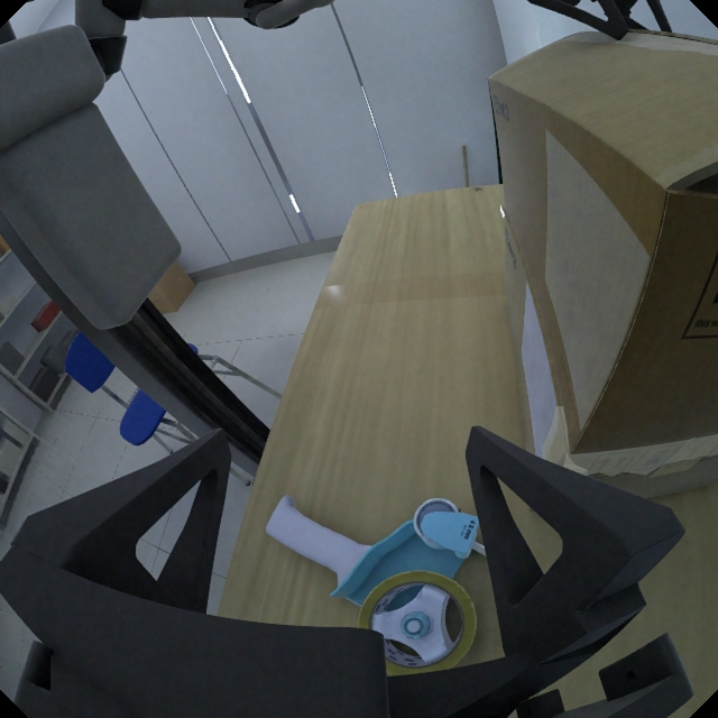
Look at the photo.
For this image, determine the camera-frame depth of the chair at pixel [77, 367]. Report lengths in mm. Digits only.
958
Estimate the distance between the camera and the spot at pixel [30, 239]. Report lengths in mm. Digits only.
242
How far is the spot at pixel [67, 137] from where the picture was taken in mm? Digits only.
225
